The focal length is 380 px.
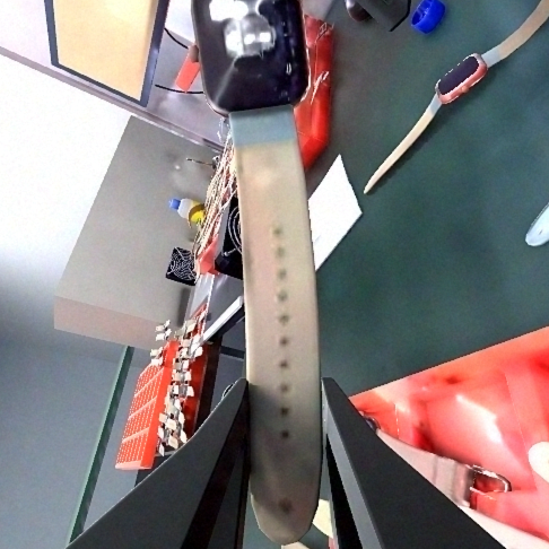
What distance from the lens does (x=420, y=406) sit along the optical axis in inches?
10.34

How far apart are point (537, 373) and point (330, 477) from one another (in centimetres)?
16.1

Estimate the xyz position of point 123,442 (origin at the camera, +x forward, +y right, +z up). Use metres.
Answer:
(1.430, -0.574, -0.637)

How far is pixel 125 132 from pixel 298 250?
1.831 m

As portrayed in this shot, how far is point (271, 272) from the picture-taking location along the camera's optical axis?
0.107 m

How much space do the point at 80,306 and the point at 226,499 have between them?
4.672 feet

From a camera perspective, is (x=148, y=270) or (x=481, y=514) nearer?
(x=481, y=514)

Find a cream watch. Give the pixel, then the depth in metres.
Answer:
[260, 38], 0.117 metres

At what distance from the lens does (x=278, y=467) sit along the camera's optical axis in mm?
102

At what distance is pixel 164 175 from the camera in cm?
169.0

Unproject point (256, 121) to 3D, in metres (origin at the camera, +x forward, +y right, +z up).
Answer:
(0.121, -0.006, 0.049)

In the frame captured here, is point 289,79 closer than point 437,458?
Yes

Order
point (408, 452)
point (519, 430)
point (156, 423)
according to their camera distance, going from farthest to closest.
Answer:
point (156, 423) > point (408, 452) > point (519, 430)

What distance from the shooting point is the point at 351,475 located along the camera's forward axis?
64mm

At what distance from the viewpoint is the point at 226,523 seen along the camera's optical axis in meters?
0.086

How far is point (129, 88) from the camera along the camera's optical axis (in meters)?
1.106

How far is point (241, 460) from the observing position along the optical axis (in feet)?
0.313

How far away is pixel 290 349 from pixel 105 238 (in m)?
1.494
